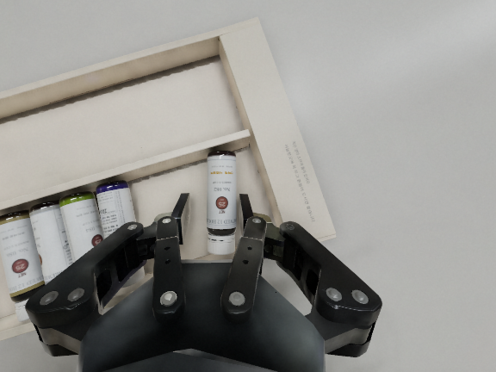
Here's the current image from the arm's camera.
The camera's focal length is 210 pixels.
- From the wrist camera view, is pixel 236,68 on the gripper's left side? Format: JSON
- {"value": false}
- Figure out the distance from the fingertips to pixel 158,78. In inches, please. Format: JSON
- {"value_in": 4.9}
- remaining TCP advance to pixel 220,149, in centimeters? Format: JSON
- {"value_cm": 1.1}
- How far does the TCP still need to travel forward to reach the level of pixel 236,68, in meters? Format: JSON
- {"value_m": 0.027}
